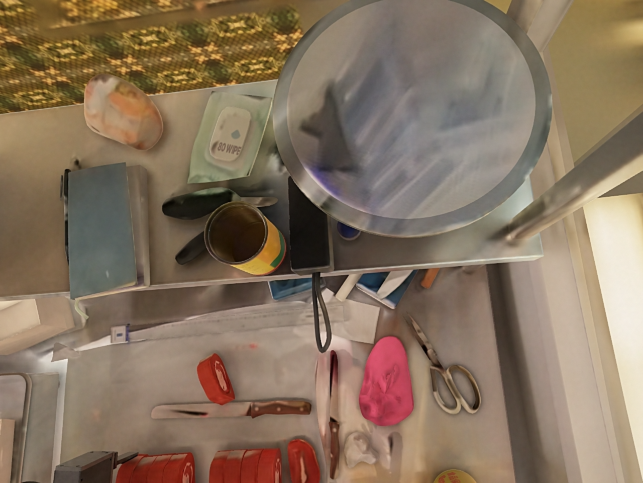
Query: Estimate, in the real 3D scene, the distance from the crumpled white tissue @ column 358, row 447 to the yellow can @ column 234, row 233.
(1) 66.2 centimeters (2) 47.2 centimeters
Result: (2) 47.2 centimeters
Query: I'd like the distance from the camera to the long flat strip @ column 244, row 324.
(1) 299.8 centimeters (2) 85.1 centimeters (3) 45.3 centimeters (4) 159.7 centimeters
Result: (2) 85.1 centimeters
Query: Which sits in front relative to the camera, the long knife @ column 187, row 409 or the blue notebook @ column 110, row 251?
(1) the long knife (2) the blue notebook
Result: (2) the blue notebook
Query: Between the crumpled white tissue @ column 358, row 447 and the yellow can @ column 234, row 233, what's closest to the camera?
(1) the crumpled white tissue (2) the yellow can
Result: (2) the yellow can
